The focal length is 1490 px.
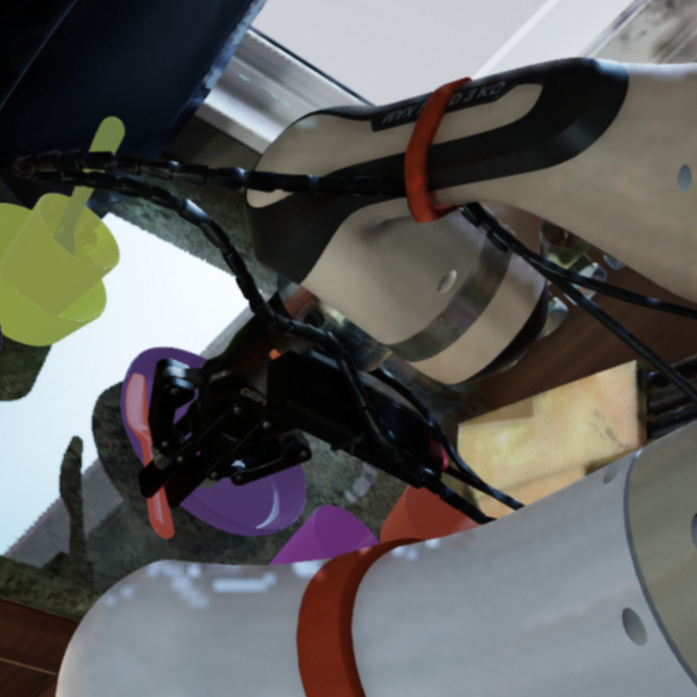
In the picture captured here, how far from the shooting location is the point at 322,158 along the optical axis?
77.2 cm

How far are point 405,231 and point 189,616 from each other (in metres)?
0.310

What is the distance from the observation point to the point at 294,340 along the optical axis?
935mm

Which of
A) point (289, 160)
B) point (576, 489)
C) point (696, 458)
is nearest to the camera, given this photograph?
point (696, 458)

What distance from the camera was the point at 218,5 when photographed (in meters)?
1.277

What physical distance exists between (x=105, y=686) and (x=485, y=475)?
978mm

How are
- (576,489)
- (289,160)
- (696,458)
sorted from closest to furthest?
(696,458), (576,489), (289,160)

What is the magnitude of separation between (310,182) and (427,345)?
0.147m

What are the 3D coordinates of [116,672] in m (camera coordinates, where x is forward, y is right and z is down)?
(0.532, -0.084, 0.117)

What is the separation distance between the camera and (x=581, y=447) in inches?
55.32

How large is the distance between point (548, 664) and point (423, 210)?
281mm

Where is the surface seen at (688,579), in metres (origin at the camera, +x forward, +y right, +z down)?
(0.458, 0.103, 0.070)

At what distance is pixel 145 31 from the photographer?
125.7 centimetres

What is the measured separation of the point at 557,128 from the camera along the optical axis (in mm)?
654

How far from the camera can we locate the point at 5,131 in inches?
48.90

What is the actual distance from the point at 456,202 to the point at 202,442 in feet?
1.104

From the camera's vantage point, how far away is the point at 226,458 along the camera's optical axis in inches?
39.72

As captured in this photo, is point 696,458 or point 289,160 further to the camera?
point 289,160

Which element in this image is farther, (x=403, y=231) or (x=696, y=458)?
(x=403, y=231)

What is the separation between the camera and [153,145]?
4.411ft

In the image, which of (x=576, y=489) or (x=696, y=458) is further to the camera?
(x=576, y=489)

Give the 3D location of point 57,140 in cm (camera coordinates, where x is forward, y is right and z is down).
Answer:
(128.3, -25.3, -18.0)

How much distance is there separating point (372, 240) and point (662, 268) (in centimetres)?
17.5
